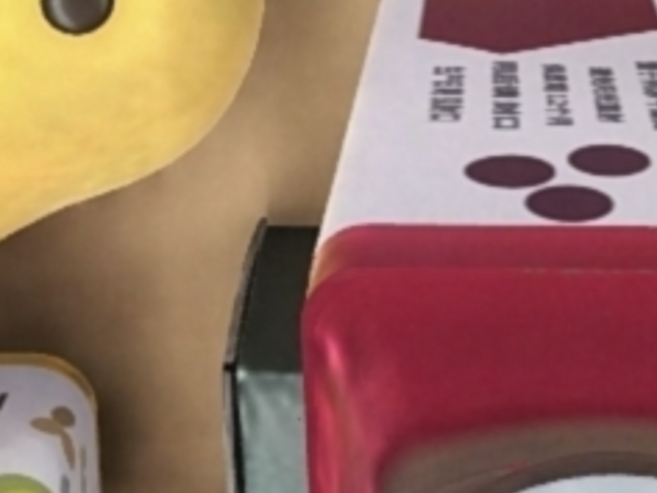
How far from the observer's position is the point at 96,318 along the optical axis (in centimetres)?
46.7

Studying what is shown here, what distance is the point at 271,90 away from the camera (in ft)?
1.45

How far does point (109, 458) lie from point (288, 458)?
0.410 ft

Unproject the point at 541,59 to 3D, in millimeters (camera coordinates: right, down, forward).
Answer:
(29, -25, 225)

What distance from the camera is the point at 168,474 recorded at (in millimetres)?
482

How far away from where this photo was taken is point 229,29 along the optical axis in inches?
14.16

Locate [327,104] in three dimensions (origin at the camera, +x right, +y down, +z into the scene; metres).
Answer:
(0.000, -0.037, 0.442)

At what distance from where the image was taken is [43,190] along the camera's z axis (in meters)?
0.37

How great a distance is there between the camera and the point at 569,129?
0.20 metres

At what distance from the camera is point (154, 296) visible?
46.4 centimetres

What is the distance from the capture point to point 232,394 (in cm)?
37.5

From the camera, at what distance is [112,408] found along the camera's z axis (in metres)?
0.48

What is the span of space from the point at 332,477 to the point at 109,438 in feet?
1.07

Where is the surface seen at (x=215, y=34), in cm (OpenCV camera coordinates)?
(-2.3, -4.4, 35.6)
